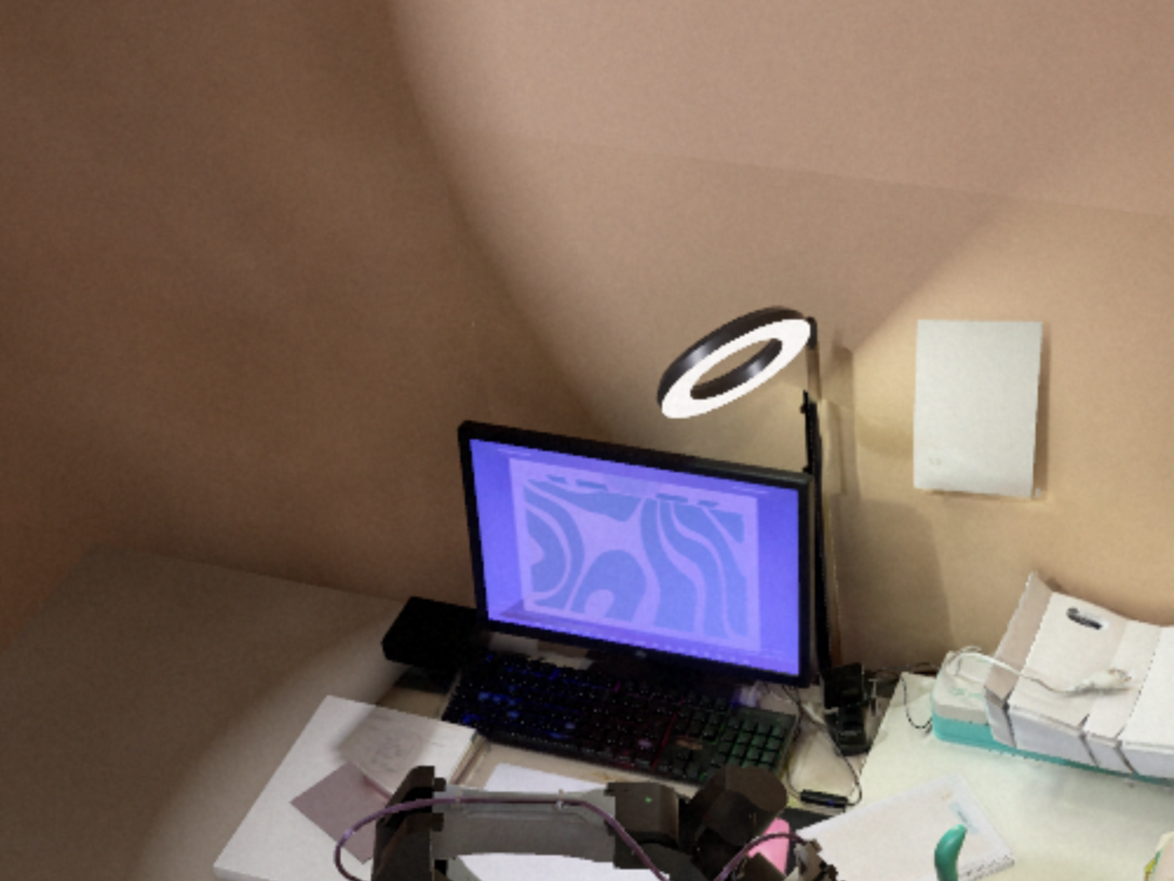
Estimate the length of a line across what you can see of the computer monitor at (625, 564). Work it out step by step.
True span ≈ 44.8 cm
Edges: (469, 540), (814, 594)
Span in pixels = √((814 − 469)² + (594 − 540)²) = 349 px
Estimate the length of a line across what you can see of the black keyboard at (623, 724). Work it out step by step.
True span ≈ 44.5 cm
Edges: (453, 689), (783, 757)
Span in pixels = √((783 − 453)² + (757 − 689)²) = 337 px
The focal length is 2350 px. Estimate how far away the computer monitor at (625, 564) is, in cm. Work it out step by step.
Distance from the camera = focal length × true span / span in pixels = 2350 × 44.8 / 349 = 301.7 cm
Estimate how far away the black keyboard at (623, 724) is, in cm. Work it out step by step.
Distance from the camera = focal length × true span / span in pixels = 2350 × 44.5 / 337 = 310.3 cm
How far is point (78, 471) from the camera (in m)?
3.357
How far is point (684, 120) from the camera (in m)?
2.545
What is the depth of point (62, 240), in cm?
303.5
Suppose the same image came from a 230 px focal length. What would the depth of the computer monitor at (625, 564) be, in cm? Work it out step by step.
Distance from the camera = focal length × true span / span in pixels = 230 × 44.8 / 349 = 29.5 cm
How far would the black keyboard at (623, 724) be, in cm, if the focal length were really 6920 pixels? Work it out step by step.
Distance from the camera = focal length × true span / span in pixels = 6920 × 44.5 / 337 = 913.8 cm
